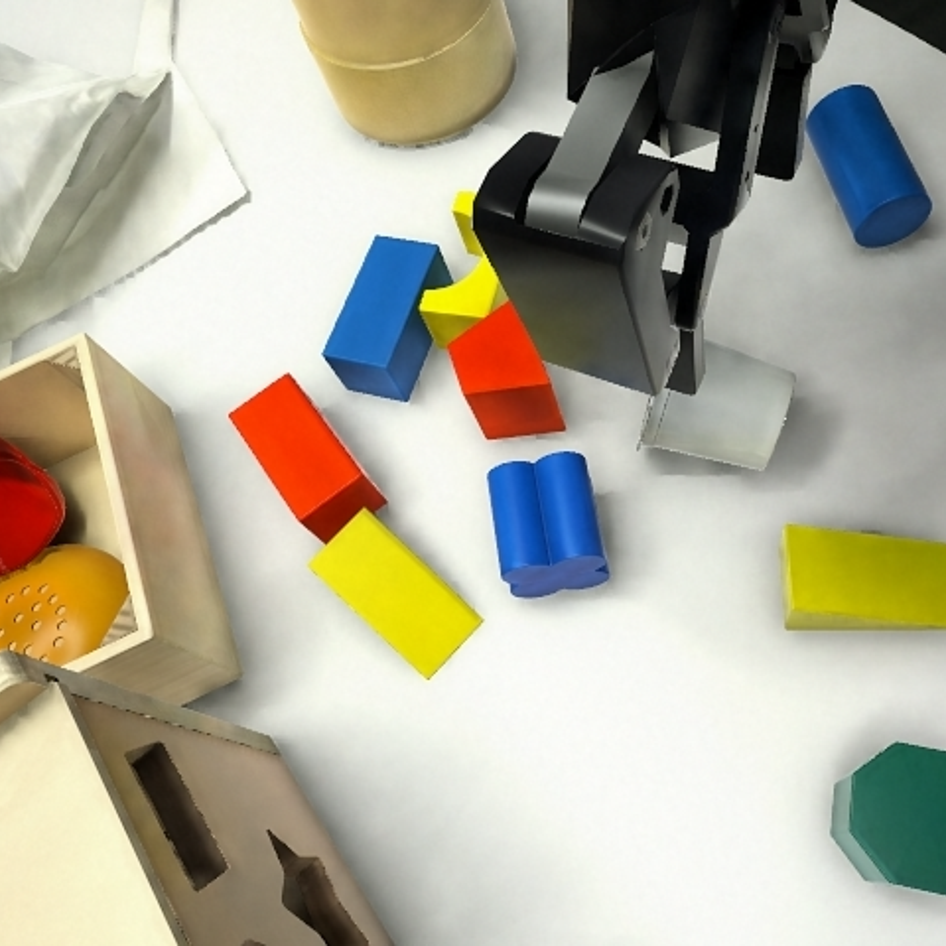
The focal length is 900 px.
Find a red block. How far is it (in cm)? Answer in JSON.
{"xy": [527, 406], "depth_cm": 33.8}
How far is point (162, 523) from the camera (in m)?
0.332
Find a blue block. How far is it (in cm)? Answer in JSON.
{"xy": [560, 495], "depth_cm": 30.8}
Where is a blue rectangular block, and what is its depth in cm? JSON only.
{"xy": [357, 351], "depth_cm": 35.6}
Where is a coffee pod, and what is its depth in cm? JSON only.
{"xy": [724, 399], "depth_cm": 30.8}
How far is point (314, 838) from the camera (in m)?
0.296
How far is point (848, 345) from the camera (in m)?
0.351
